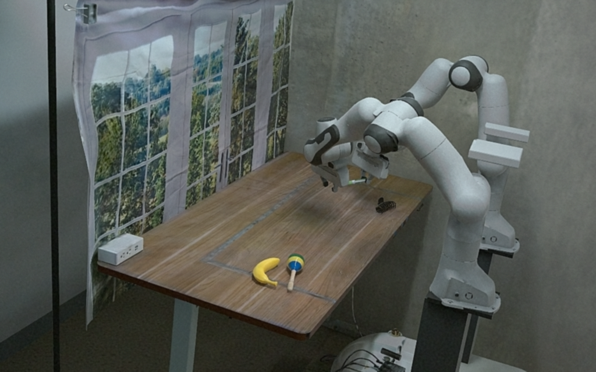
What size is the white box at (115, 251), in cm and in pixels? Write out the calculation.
Real size ≈ 15.6 cm
Endpoints: (100, 260), (142, 237)
Apparent size = sqrt((142 - 100)^2 + (260 - 237)^2) = 48 px
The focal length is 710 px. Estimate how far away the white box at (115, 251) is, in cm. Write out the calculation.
Depth = focal length * real size / apparent size = 710 * 15.6 / 48 = 230.8 cm
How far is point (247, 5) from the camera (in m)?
2.790
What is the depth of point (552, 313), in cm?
321.1
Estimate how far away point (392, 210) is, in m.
2.917
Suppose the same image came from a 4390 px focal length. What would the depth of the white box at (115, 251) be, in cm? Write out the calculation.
Depth = focal length * real size / apparent size = 4390 * 15.6 / 48 = 1426.8 cm
